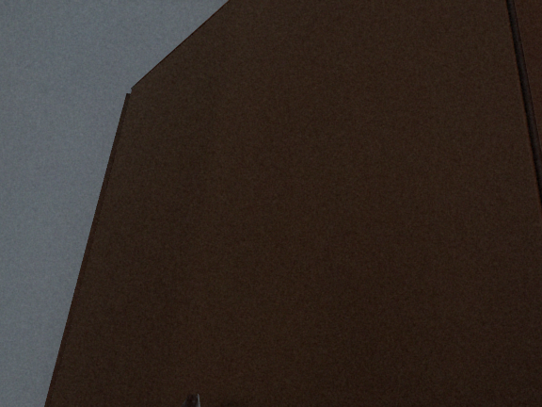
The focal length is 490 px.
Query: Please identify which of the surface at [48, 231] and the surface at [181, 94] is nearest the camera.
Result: The surface at [181, 94]
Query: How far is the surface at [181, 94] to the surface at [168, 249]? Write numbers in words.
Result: Seventy-one millimetres
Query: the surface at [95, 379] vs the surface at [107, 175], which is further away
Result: The surface at [107, 175]
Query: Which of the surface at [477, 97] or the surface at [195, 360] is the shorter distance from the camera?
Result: The surface at [477, 97]
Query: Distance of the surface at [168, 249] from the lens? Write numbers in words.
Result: One hundred fifty-seven millimetres
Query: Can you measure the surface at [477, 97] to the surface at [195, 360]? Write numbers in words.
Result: Ninety millimetres
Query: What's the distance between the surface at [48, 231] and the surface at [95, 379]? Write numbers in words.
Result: One hundred forty-nine millimetres
